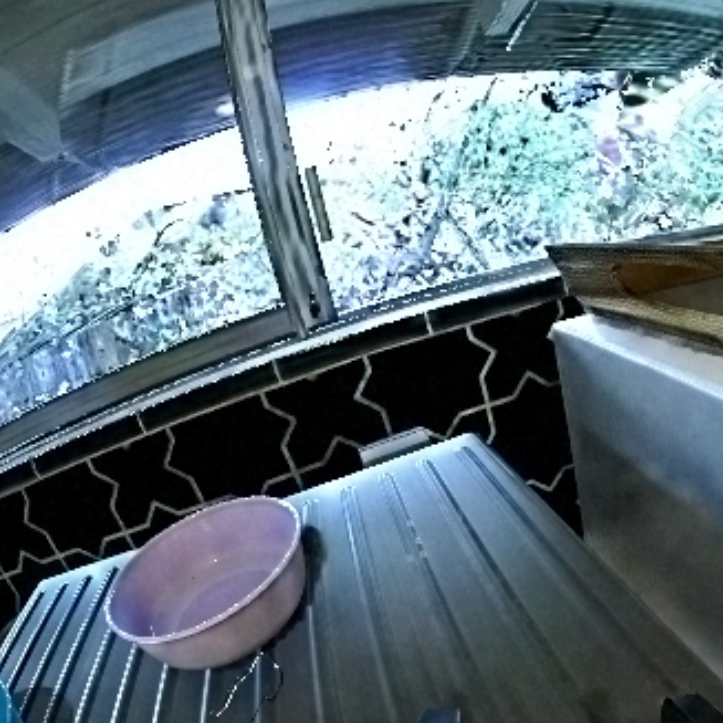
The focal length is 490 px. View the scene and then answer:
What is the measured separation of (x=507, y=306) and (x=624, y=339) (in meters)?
0.180

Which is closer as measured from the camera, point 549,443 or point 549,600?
point 549,600

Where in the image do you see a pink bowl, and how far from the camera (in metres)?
(186, 620), 0.238 metres

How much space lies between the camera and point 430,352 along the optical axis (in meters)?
0.494

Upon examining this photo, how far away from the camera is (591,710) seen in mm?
119

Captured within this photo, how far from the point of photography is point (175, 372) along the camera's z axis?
21.07 inches

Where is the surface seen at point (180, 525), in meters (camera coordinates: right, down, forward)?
(-0.114, 0.093, 0.276)

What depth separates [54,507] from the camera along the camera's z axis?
1.580ft

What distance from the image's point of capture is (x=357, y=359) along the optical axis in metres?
0.488

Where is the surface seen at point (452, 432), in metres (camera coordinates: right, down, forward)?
(0.095, 0.075, 0.512)

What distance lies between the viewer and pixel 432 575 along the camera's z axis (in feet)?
0.721

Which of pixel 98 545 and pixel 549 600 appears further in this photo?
pixel 98 545

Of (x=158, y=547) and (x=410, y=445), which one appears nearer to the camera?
(x=158, y=547)

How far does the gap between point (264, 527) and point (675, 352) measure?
27.4cm

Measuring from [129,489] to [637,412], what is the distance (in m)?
0.492

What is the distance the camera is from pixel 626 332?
331 millimetres

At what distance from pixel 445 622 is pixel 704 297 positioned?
1.116ft

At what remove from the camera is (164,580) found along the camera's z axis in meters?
0.258
